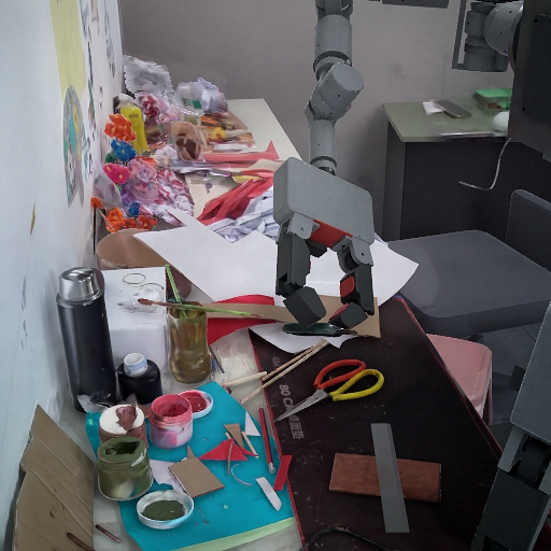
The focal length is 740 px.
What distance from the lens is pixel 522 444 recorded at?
1.831 ft

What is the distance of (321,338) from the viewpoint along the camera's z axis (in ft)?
4.220

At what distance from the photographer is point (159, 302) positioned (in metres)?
1.167

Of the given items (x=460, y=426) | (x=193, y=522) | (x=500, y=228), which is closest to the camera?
(x=193, y=522)

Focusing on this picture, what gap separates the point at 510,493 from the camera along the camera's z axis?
561 mm

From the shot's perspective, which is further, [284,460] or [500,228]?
[500,228]

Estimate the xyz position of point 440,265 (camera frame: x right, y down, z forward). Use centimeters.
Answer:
(51.1, -3.2, 228.8)

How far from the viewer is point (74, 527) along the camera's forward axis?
0.856 metres

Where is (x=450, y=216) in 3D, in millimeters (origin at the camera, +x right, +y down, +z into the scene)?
(678, -228, 2871)

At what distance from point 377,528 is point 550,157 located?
0.617m

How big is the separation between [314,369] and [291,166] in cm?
33.3

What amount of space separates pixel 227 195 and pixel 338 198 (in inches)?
21.18

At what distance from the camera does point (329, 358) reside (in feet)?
4.049

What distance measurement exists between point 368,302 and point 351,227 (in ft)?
0.447

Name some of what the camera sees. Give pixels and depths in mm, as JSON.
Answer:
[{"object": "white paper scraps", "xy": [263, 200], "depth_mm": 1632}, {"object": "teal paper sheet", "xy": [214, 519], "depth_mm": 904}, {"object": "black thermos", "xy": [79, 333], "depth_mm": 1053}, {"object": "desk mat", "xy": [419, 368], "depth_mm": 1193}, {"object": "olive brush jar", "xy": [184, 354], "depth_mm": 1163}, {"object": "leaning cardboard sheet", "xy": [54, 476], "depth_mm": 883}]

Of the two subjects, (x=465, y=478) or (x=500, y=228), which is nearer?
(x=465, y=478)

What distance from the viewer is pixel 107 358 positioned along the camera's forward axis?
3.580ft

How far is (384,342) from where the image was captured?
1.269 meters
